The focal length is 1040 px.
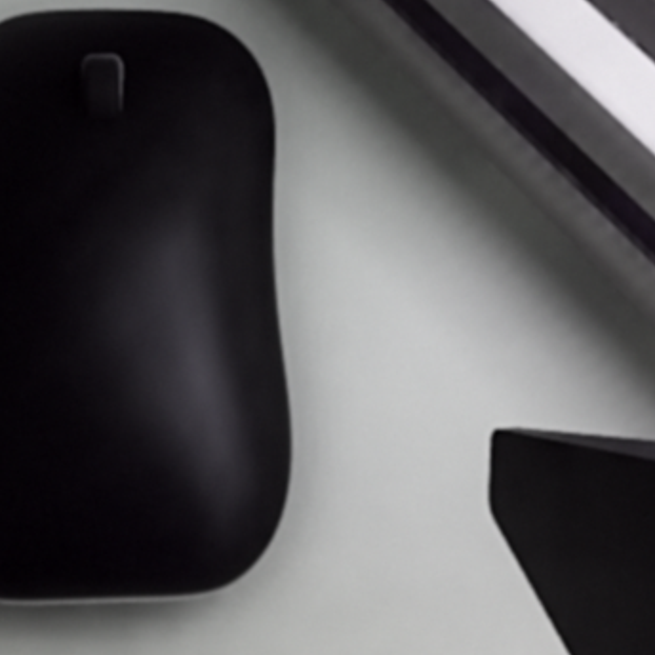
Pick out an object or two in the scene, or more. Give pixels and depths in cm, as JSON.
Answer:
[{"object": "computer mouse", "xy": [58, 480], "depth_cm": 15.6}]

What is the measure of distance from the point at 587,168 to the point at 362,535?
8.3cm

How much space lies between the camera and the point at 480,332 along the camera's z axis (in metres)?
0.207

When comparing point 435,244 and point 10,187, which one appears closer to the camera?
point 10,187

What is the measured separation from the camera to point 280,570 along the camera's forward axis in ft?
0.616

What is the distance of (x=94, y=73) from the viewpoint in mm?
176

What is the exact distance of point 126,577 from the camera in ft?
0.529

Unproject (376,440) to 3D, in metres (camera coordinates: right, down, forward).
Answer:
(0.009, 0.021, 0.197)

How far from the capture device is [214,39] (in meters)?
0.201

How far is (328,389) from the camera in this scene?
0.199 meters

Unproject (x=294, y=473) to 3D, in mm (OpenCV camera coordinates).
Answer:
(-6, 27, 193)

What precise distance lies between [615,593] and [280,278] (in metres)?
0.119

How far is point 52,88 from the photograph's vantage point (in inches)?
7.08

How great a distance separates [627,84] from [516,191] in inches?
1.61

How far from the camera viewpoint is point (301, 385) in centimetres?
19.9
